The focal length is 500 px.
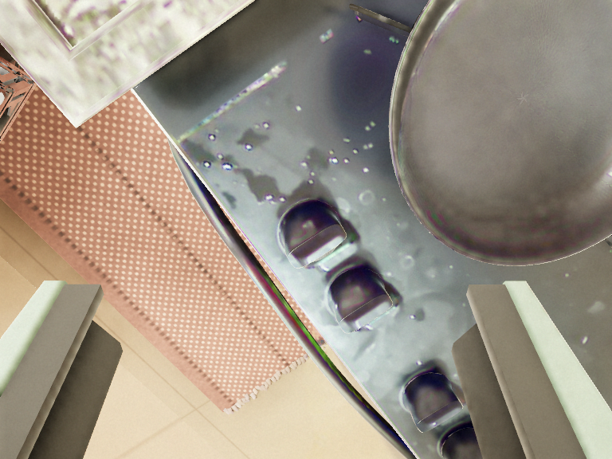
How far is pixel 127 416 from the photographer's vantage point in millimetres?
1335

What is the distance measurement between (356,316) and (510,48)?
191 mm

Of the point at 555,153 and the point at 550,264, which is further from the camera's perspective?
the point at 550,264

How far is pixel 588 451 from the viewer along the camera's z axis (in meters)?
0.074

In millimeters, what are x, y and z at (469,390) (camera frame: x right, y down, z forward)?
(34, 34, 103)

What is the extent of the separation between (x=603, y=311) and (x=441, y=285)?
6.14 inches

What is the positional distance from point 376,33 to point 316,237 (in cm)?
12.7

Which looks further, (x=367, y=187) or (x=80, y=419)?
(x=367, y=187)

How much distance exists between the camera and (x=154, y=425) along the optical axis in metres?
1.364

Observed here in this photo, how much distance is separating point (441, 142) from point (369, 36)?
7.7cm

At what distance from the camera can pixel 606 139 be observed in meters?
0.306

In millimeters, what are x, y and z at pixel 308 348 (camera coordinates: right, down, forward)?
(3, 128, 536)

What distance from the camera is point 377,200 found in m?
0.341

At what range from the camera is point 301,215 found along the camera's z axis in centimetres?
32.1

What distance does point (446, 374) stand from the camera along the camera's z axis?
41.7 centimetres

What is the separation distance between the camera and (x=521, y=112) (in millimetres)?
290

